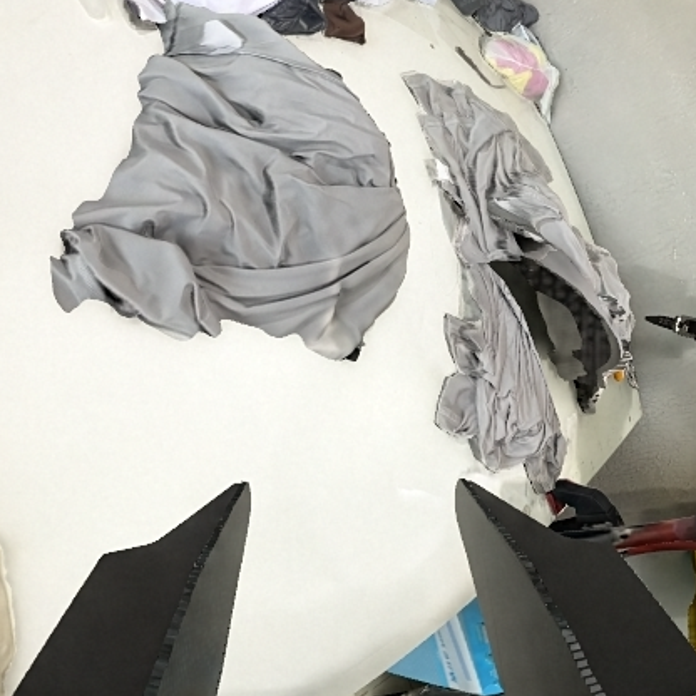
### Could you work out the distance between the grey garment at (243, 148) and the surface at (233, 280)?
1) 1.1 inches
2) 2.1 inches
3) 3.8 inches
3

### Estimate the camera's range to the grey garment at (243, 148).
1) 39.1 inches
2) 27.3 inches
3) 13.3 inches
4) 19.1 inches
3

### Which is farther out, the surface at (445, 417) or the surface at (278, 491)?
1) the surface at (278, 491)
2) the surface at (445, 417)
2

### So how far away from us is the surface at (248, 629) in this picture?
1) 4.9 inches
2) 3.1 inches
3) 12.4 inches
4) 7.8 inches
3

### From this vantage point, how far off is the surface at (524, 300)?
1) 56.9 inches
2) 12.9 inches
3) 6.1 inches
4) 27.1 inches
4

